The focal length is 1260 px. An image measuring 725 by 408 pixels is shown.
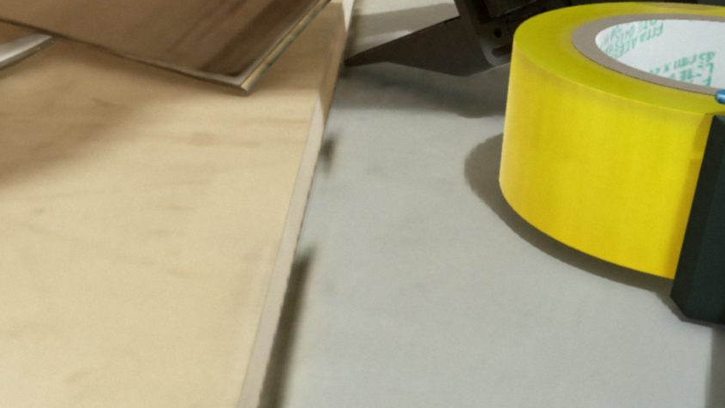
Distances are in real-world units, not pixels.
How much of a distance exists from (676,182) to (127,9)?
241mm

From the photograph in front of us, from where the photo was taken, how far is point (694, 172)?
12.26 inches

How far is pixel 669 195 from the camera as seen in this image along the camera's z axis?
0.316m

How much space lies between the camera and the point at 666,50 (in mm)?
396

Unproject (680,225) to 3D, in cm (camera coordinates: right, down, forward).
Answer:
(8.0, 0.5, 31.7)

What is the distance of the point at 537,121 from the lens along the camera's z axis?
0.341m

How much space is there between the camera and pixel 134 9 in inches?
18.67

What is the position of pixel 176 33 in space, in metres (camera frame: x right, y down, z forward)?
(-0.068, -0.062, 0.460)

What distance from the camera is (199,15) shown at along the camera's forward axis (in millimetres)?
468

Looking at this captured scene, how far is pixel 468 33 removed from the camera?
0.435 meters

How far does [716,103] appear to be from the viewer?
0.314 metres

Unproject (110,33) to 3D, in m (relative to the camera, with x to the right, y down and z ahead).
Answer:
(-0.092, -0.062, 0.462)

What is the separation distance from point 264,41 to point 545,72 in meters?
0.146

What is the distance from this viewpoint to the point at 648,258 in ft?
1.063

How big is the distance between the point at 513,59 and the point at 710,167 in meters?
0.078

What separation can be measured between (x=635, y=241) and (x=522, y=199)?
0.040 m
